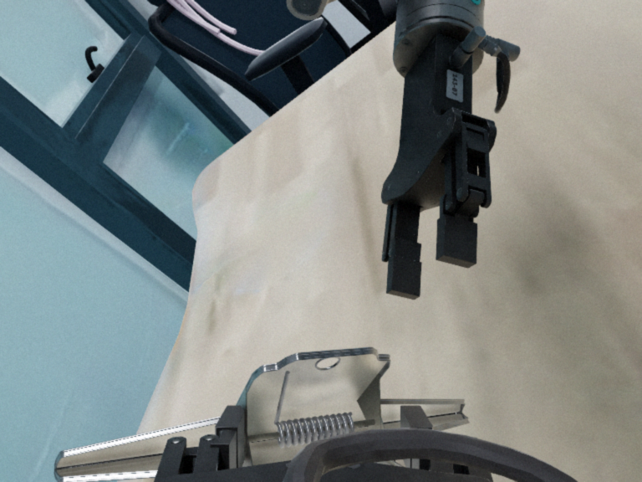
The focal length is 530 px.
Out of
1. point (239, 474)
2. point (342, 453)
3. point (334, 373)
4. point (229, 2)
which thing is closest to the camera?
point (342, 453)

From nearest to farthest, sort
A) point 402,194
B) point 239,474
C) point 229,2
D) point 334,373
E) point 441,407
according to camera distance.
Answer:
1. point 239,474
2. point 334,373
3. point 441,407
4. point 402,194
5. point 229,2

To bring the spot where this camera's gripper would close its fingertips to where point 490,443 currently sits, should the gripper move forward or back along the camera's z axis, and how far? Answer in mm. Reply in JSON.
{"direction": "back", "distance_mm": 125}

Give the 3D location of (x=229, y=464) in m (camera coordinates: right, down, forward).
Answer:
(-0.028, 0.069, 0.164)

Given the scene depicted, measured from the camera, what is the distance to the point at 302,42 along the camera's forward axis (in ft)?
4.05

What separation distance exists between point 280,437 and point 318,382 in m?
0.02

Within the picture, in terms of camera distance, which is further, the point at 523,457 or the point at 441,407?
the point at 441,407

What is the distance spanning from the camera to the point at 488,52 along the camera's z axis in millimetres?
294

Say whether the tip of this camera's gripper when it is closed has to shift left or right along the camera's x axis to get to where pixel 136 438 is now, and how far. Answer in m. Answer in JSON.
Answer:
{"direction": "left", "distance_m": 0.070}

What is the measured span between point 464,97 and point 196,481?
0.25 meters

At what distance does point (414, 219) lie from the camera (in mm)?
322

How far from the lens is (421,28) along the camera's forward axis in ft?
1.04

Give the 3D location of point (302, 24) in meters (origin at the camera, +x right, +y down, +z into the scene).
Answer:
(-0.064, -0.734, 1.816)

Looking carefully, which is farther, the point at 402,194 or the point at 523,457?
the point at 402,194

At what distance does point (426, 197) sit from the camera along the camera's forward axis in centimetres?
30.2

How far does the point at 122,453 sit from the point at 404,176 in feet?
0.66

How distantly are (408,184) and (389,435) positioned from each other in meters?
0.24

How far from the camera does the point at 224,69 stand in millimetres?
1507

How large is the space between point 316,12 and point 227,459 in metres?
0.29

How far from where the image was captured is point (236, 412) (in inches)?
7.43

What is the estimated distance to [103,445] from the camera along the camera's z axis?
19.8cm

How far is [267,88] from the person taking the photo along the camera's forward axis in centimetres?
159.7

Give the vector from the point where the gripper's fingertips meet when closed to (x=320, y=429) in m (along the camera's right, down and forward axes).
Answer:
(-0.001, 0.000, 0.003)

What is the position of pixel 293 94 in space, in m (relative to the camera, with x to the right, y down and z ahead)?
(-0.086, -0.459, 1.683)

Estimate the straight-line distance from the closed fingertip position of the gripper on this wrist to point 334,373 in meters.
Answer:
0.02

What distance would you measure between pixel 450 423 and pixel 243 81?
1.41 metres

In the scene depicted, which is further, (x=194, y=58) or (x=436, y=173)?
(x=194, y=58)
